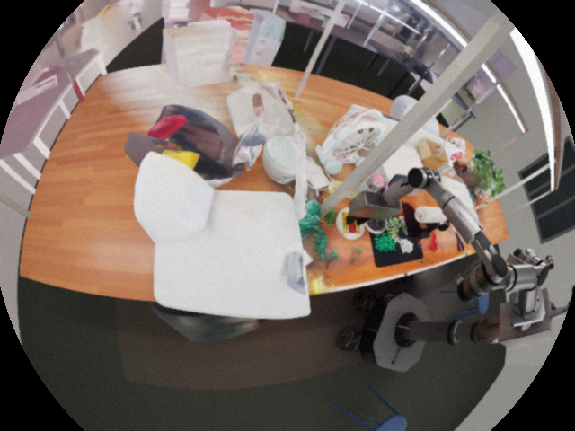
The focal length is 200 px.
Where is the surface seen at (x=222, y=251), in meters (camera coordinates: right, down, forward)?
(-0.147, 0.082, 0.440)

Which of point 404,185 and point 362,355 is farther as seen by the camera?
point 362,355

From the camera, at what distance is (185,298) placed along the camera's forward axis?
0.38 meters

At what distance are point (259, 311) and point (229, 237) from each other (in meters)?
0.18

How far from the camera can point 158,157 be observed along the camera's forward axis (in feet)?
1.07

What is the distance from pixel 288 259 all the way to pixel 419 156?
2.735 ft

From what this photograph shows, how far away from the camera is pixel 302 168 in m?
0.51

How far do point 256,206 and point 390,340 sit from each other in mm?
1205

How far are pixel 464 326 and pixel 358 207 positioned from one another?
926 mm

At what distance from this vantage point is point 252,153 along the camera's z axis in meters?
0.50

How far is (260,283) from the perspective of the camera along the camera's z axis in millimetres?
439

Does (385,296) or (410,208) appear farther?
(385,296)

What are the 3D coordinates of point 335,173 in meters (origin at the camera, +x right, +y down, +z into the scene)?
(0.185, -0.161, 0.762)

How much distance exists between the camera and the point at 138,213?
35.1 cm

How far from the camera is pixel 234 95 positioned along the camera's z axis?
62.5 centimetres

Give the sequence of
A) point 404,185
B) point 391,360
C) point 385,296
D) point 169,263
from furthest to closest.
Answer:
point 385,296 → point 391,360 → point 404,185 → point 169,263

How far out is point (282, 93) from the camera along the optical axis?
68.0 cm
